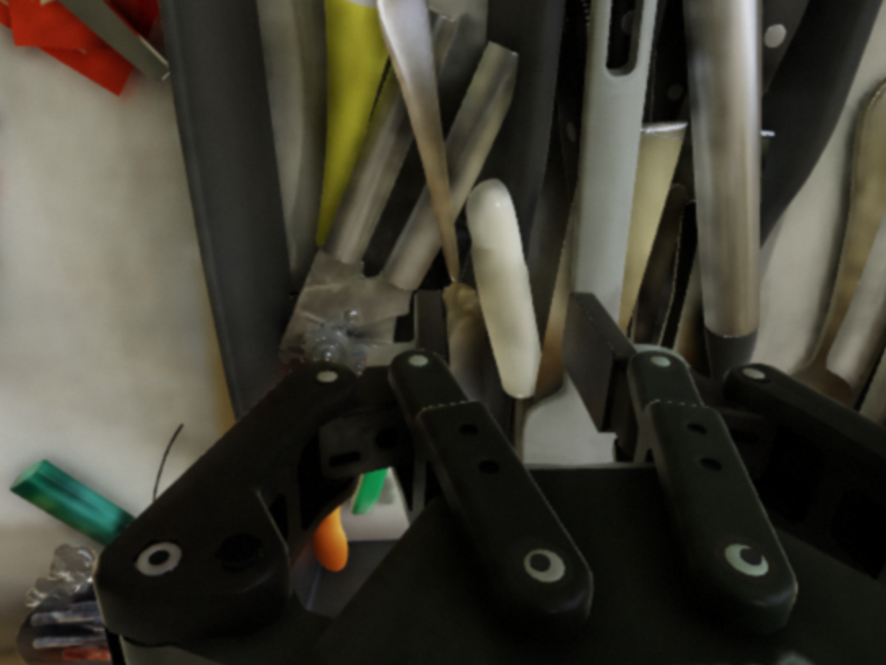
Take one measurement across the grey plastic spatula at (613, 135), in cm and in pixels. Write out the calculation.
True size ≈ 2.0 cm
Opposite edges: (581, 132), (640, 139)
Size in pixels = sqrt((640 - 581)^2 + (139 - 132)^2) = 59 px
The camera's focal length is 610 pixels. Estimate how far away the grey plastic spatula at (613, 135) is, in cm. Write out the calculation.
Depth = focal length * true size / size in pixels = 610 * 2.0 / 59 = 20.7 cm
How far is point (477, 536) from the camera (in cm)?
7.8
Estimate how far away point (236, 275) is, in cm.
23.2
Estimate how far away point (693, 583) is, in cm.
7.5
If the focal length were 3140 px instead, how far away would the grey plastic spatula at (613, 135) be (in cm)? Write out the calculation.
Depth = focal length * true size / size in pixels = 3140 * 2.0 / 59 = 106.4 cm
